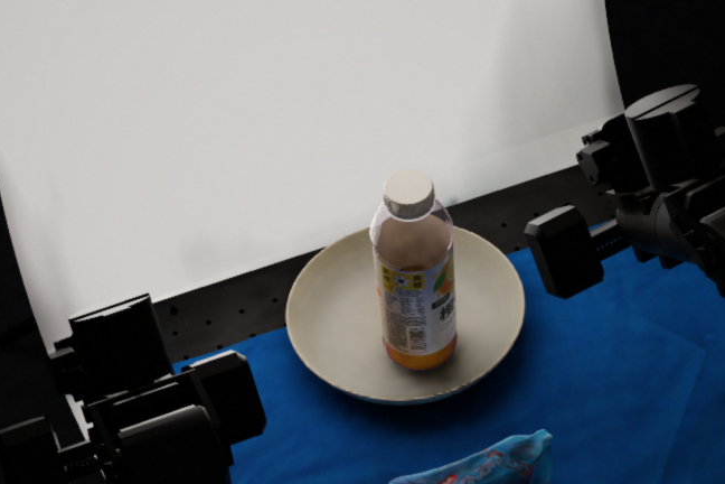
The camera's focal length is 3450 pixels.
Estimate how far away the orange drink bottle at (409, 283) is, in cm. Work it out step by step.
Actual span ≈ 6.4 cm
Opposite edges: (377, 285), (455, 282)
Apparent span = √((455 − 377)² + (285 − 282)²) = 78 px
Depth = focal length × actual span / apparent span = 3450 × 6.4 / 78 = 283.1 cm
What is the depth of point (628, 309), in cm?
289.5
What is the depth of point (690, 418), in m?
2.811
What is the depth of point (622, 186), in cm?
256.0
